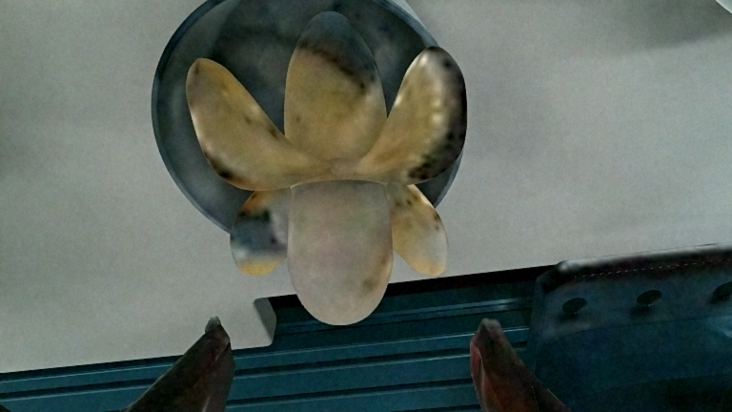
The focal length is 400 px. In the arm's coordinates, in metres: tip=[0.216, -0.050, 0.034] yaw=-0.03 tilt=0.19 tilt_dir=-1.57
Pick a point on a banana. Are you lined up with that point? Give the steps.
Banana: pixel (309, 184)
Spot straight below the gripper: (356, 275)
Gap right in the image ≈ -0.016 m
Gap up in the image ≈ 0.021 m
Image right, in the arm's axes = (cos(yaw), sin(yaw)) = (cos(-0.03), sin(-0.03)) = (1.000, -0.030)
Image up, in the arm's axes = (-sin(yaw), cos(yaw)) = (0.030, 1.000)
Move = gap right · image right + gap up · image up = -0.016 · (1.000, -0.030) + 0.021 · (0.030, 1.000) = (-0.015, 0.021) m
New position = tip + move = (0.216, -0.050) + (-0.015, 0.021) = (0.201, -0.029) m
Distance to move = √((-0.015)² + 0.021²) = 0.026 m
Lined up (within 0.02 m)? 0.026 ≥ 0.02, so no
